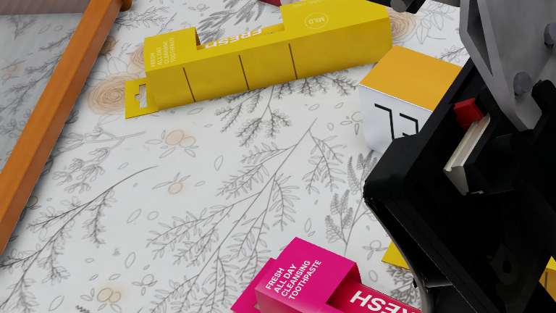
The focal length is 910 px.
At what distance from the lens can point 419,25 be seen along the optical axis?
58.8 centimetres

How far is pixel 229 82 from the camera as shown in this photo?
0.566 meters

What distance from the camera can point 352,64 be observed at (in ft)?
1.867

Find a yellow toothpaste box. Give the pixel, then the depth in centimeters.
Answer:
(300, 48), 55.4 centimeters

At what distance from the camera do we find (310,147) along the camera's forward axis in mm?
531

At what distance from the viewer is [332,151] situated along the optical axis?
1.722 ft

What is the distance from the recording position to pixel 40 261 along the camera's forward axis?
50.8 cm

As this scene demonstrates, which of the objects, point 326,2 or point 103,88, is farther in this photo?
point 103,88

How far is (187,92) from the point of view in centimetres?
56.7

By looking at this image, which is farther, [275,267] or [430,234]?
[275,267]

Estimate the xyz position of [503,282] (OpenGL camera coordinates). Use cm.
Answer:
(5.7, -3.2, -23.0)

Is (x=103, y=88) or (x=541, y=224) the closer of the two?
(x=541, y=224)

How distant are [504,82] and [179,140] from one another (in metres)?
0.358

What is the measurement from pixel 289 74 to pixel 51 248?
0.179 m

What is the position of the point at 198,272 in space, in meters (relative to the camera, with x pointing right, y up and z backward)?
(-0.042, -0.062, -0.482)

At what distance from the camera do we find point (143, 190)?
1.744 ft

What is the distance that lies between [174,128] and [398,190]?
1.181ft

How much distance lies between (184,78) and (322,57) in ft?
0.283
